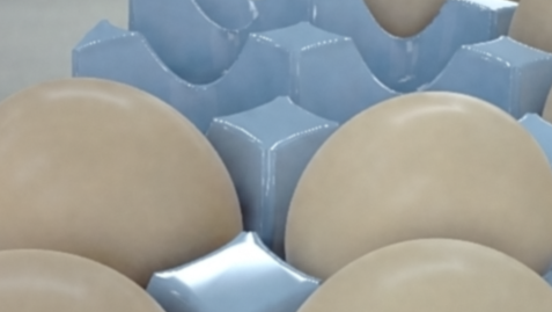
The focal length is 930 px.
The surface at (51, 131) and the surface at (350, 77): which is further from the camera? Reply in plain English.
The more distant is the surface at (350, 77).
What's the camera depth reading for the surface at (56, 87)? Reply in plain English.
Its depth is about 5.5 inches.
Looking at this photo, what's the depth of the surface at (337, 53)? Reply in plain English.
About 8.1 inches from the camera.
